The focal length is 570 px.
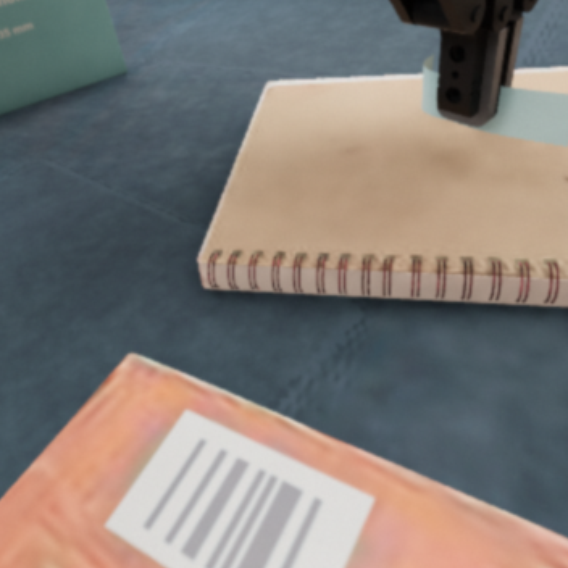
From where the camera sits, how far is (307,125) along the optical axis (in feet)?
0.94

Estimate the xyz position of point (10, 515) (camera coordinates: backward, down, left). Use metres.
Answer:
(-0.114, 0.048, 0.056)

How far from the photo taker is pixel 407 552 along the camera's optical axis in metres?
0.10

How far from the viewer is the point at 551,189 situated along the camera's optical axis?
9.04 inches

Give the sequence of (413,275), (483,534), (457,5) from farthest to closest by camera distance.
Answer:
1. (413,275)
2. (457,5)
3. (483,534)

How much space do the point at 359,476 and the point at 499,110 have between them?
170 millimetres

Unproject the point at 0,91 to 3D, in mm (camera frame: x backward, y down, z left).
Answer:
(-363, -128, 189)

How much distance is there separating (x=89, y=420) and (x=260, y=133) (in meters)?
0.20

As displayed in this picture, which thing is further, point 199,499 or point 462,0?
point 462,0

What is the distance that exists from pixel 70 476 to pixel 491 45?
19.4cm

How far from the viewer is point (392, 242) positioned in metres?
0.22

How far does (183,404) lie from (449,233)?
0.428 feet

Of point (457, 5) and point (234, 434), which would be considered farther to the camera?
point (457, 5)

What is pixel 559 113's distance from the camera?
0.719 feet

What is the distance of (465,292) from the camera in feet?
0.68

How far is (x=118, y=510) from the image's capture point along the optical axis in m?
0.11

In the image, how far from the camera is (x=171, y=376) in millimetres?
136
